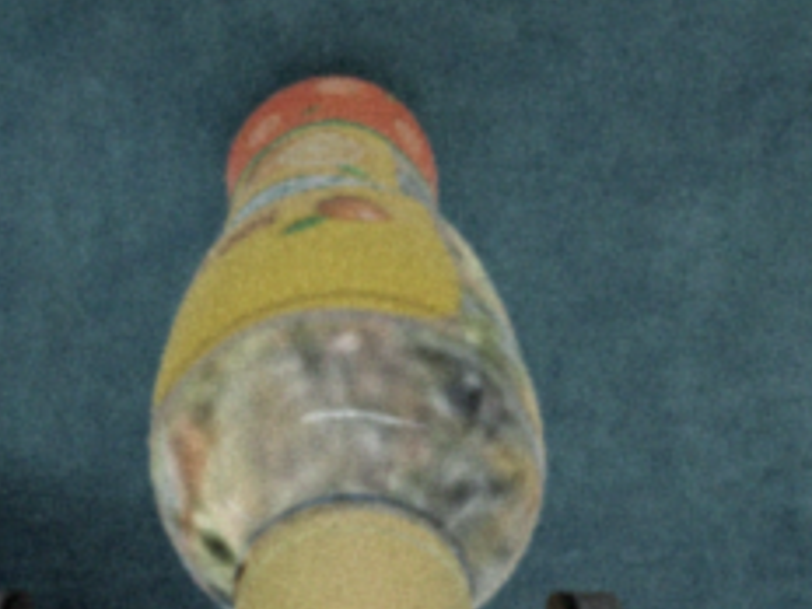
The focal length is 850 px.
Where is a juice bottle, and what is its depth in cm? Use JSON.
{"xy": [386, 327], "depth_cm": 12.3}
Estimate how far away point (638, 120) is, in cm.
29.5
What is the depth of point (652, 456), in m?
0.344
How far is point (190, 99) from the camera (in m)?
0.295
